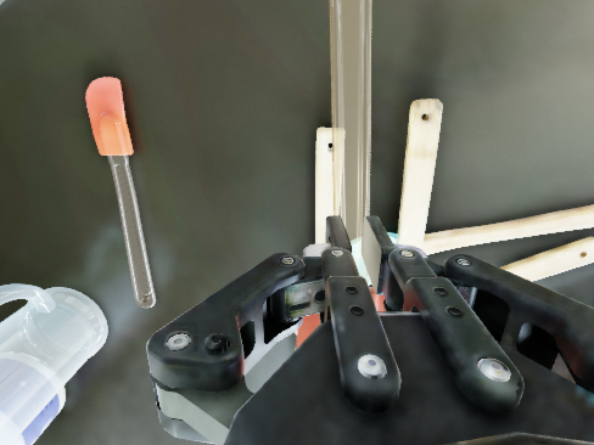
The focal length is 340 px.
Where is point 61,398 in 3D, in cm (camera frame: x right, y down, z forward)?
(-29.5, 22.0, 43.7)

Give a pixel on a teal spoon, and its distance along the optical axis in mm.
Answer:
(571, 221), 309 mm

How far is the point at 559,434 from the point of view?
0.067 metres

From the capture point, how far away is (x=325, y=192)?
0.320 m

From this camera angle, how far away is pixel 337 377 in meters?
0.078

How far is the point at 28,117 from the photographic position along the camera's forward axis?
1.069 ft

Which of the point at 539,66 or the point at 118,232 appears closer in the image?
the point at 539,66

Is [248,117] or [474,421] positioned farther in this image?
[248,117]

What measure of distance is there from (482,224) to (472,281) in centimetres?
24.6

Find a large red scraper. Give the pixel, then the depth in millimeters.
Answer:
(354, 168), 168 millimeters

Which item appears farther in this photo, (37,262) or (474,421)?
(37,262)

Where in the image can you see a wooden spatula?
(414, 219)

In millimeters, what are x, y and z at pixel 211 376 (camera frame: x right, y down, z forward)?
(-19, 35, 79)

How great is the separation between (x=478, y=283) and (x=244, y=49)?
0.267 m

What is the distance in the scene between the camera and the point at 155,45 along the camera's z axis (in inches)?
11.61

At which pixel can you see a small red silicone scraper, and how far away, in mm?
(115, 127), 311 mm

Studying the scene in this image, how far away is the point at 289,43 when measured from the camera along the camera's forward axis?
0.939 ft

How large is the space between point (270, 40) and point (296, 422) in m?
0.293

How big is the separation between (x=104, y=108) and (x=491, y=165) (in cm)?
35.5

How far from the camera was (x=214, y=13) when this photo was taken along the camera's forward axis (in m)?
0.283

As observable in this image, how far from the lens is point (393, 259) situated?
0.124 m
